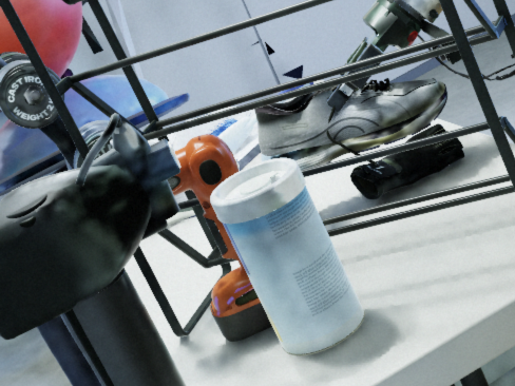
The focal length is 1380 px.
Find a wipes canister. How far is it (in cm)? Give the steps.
Pixel: (298, 293)
Edge pixels: (257, 294), (338, 256)
Apparent size = sqrt((338 - 257)^2 + (294 - 256)^2) = 89 px
Physical size: about 10.6 cm
Depth = focal length * physical size / apparent size = 1380 * 10.6 / 89 = 164.4 cm
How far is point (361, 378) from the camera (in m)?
1.54
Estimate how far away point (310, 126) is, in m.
1.91
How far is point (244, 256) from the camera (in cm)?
160.2
